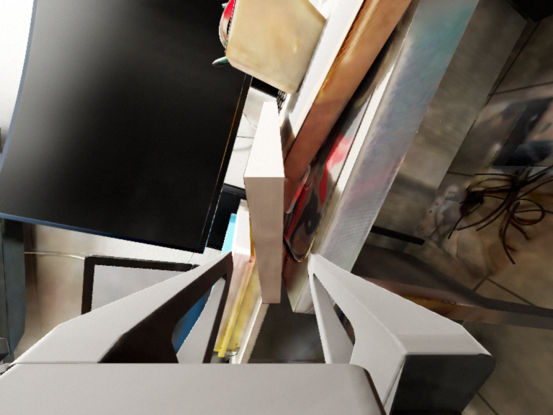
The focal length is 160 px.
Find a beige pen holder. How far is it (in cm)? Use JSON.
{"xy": [270, 47], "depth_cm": 20.0}
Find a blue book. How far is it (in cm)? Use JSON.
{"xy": [227, 246], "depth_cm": 29.4}
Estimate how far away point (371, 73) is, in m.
0.14
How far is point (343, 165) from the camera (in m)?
0.15
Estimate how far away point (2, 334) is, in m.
0.51
